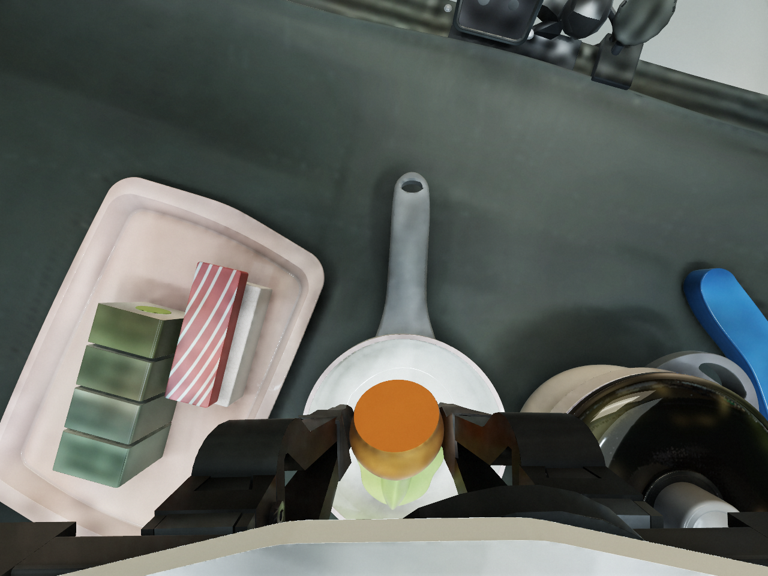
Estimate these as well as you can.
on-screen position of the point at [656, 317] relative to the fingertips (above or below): above
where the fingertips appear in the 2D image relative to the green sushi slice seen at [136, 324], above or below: below
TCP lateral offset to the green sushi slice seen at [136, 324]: 5.4 inches left
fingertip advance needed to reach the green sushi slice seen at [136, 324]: 1.1 inches
